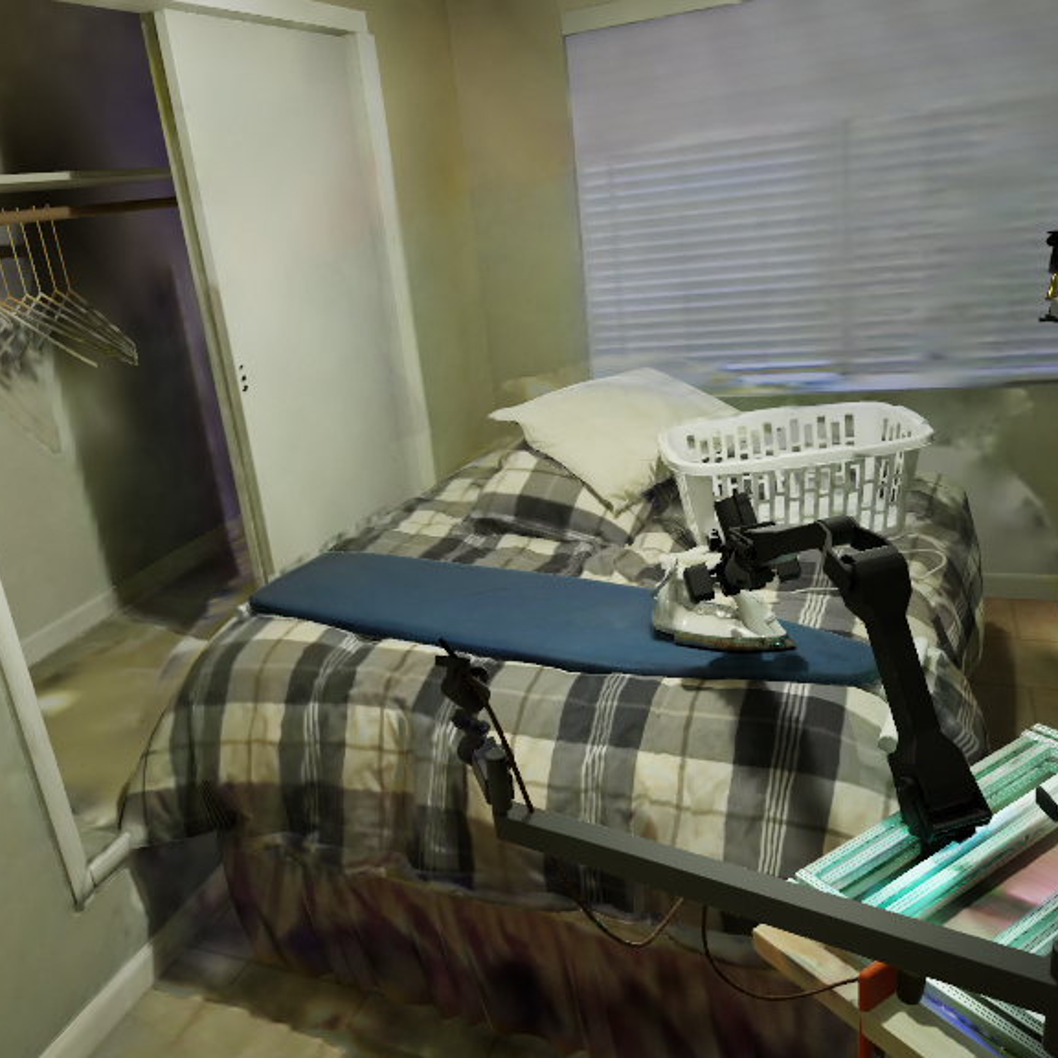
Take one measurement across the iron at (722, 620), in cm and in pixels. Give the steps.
True size ~ 25.2 cm
Edges: (657, 599), (795, 644)
Apparent size = sqrt((795 - 657)**2 + (644 - 599)**2) = 145 px
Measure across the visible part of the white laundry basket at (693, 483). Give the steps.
True size ~ 52.5 cm
Edges: (678, 479), (916, 467)
Apparent size = sqrt((916 - 678)**2 + (479 - 467)**2) = 238 px
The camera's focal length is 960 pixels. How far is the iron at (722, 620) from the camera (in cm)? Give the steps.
Distance = focal length * true size / apparent size = 960 * 25.2 / 145 = 166.8 cm
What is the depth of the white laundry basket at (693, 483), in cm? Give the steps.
Distance = focal length * true size / apparent size = 960 * 52.5 / 238 = 211.8 cm
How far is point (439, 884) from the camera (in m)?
1.74
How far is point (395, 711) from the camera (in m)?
1.81
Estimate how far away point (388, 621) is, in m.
1.99
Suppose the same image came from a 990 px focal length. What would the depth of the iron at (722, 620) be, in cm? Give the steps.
Distance = focal length * true size / apparent size = 990 * 25.2 / 145 = 172.1 cm
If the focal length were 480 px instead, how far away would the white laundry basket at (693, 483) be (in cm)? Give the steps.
Distance = focal length * true size / apparent size = 480 * 52.5 / 238 = 105.9 cm
